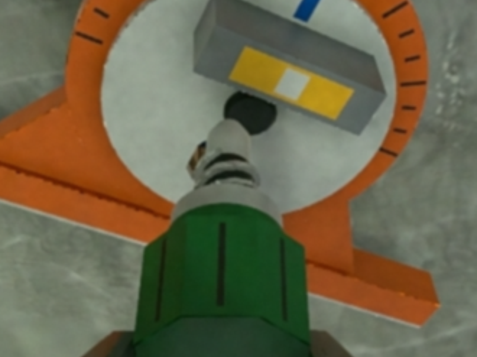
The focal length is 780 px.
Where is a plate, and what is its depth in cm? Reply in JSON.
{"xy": [324, 132], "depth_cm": 21.0}
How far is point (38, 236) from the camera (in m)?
0.300
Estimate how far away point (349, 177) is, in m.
0.221
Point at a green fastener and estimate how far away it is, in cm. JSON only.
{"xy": [227, 242], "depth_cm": 13.5}
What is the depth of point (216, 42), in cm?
17.1
